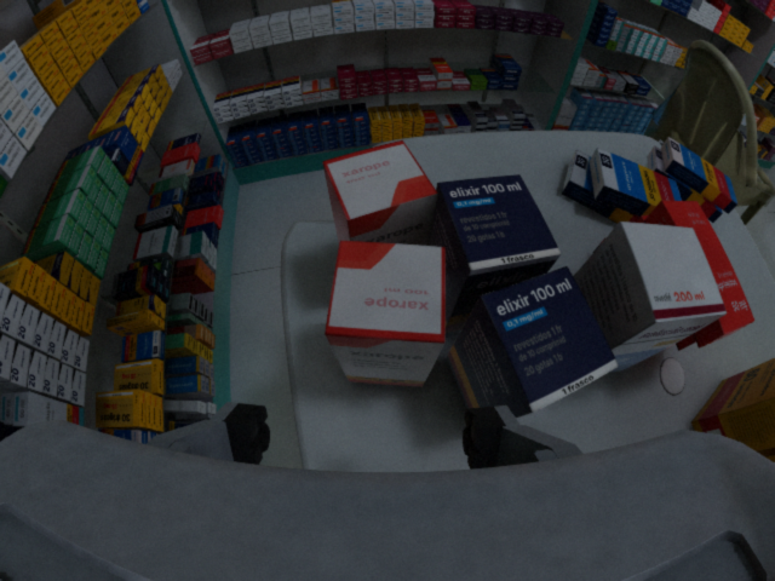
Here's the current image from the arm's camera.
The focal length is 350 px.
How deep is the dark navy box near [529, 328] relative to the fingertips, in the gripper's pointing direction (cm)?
Approximately 5.7 cm

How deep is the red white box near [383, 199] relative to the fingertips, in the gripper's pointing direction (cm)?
Approximately 10.7 cm

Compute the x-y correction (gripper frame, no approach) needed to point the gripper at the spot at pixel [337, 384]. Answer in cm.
Left: 3.3 cm, down: 5.1 cm

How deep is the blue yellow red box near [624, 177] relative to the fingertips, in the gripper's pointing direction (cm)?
Approximately 22.8 cm

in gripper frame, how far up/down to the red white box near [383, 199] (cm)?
Up: 9.0 cm

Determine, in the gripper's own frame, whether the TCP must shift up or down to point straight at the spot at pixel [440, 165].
Up

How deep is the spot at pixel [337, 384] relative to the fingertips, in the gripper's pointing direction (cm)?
Approximately 15.3 cm

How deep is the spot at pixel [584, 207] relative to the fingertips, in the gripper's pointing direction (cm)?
Approximately 26.4 cm

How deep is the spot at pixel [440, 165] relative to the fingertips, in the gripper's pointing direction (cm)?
Approximately 29.3 cm

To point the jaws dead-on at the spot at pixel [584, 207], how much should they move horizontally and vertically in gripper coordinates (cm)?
Right: 24.2 cm, up: 11.0 cm

